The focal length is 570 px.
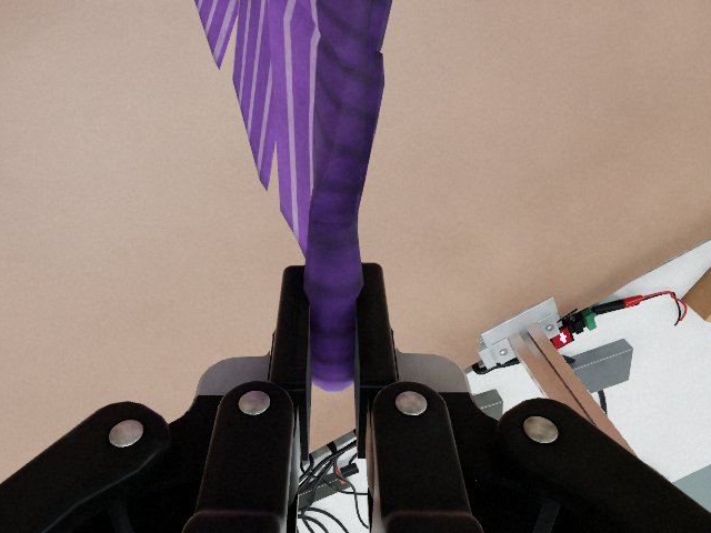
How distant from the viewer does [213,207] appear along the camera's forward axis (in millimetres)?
508

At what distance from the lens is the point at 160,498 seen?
0.082 meters

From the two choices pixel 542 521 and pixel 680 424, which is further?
pixel 680 424

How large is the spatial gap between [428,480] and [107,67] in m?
0.429

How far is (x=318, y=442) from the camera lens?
29.55 inches

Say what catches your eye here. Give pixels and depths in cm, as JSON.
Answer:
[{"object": "trousers", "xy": [328, 61], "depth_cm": 12.6}]

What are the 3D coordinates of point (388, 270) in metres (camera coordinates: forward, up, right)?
(0.605, -0.004, 0.034)

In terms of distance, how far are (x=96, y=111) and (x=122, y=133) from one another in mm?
25

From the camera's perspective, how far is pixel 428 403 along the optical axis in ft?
0.293

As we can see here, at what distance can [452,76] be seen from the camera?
19.45 inches

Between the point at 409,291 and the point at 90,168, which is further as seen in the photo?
the point at 409,291

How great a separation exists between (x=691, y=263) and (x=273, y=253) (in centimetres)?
53.0

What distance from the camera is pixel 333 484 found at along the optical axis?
2.625ft

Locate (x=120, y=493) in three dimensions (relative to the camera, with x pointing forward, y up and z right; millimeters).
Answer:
(78, -31, -33)

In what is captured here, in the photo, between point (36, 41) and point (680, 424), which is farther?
point (680, 424)

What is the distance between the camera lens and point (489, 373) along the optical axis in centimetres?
76.2

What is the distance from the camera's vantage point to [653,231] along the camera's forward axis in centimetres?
67.4
